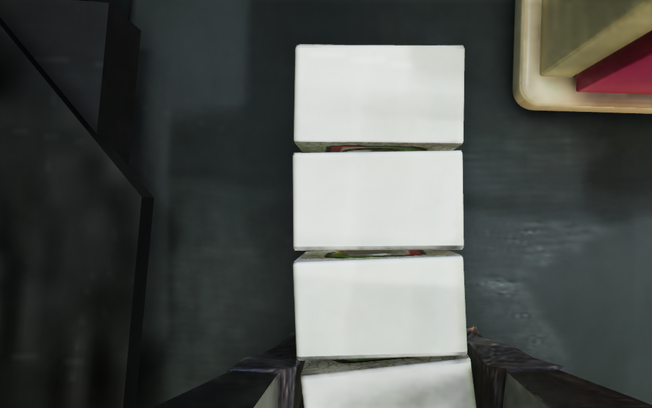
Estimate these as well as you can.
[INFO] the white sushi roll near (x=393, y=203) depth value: 12.2cm
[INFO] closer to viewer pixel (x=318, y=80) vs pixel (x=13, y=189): Pixel (x=318, y=80)
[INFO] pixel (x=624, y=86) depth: 15.9cm
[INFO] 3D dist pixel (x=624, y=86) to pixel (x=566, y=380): 9.1cm
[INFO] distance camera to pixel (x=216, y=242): 18.4cm
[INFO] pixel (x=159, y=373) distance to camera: 18.4cm
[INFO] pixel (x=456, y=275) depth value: 12.1cm
